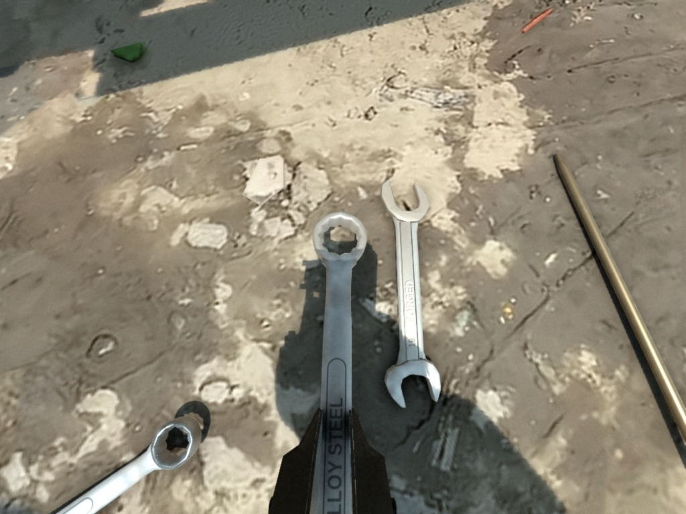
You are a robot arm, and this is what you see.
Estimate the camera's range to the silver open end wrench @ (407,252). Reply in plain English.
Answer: Approximately 19.4 cm.
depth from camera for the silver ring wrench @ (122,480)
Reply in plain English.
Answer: Somewhere near 15.8 cm.
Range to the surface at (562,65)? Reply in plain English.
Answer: That's 25.0 cm.
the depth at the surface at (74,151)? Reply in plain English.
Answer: Approximately 23.0 cm.
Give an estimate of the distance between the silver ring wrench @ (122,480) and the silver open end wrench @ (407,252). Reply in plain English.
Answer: About 23.9 cm, straight-line.
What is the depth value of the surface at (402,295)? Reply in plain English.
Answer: 18.6 cm, roughly.
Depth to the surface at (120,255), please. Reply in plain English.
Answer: I'd estimate 20.4 cm.
